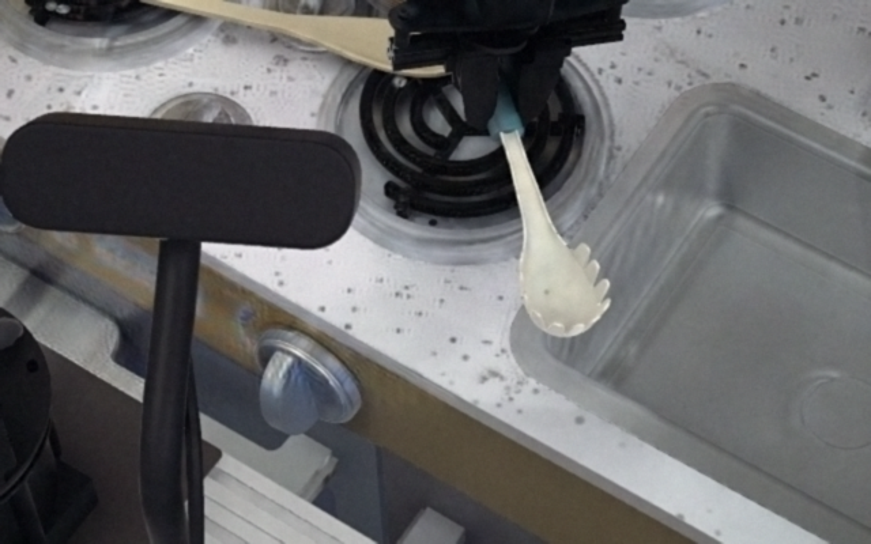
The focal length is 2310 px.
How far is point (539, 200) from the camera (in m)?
0.94
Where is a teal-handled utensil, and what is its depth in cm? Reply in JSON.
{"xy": [542, 261], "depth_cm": 93.8}
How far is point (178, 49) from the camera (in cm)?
108.6
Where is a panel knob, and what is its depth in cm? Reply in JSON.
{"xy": [287, 380], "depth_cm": 103.6}
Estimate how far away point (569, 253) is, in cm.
93.4
